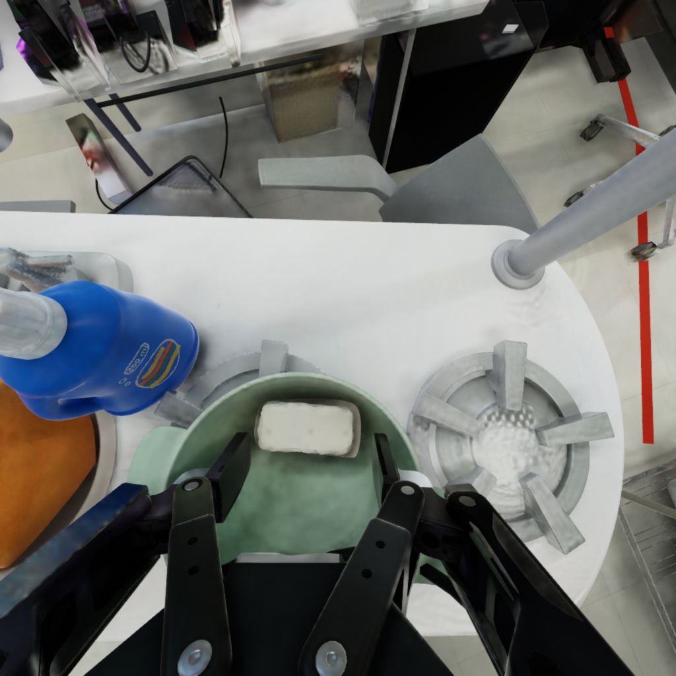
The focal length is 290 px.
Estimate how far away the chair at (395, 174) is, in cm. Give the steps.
Actual span ≈ 39.5 cm
Edge pixels: (258, 162), (518, 185)
Span in pixels = sqrt((518 - 258)^2 + (185 - 162)^2) = 261 px
Depth = focal length * actual span / span in pixels = 290 * 39.5 / 261 = 43.9 cm
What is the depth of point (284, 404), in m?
0.152
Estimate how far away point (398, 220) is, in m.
0.508
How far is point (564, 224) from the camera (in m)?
0.177
